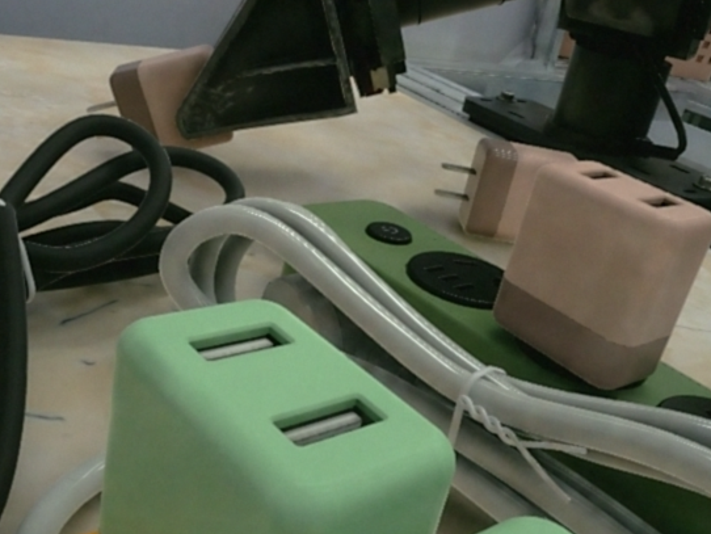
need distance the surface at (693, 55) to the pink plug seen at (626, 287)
~15.5 inches

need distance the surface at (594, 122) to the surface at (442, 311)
~13.4 inches

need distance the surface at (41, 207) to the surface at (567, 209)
~5.8 inches

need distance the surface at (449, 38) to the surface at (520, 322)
~27.5 inches

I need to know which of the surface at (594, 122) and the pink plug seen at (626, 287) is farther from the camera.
the surface at (594, 122)

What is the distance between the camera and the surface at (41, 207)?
~9.7 inches

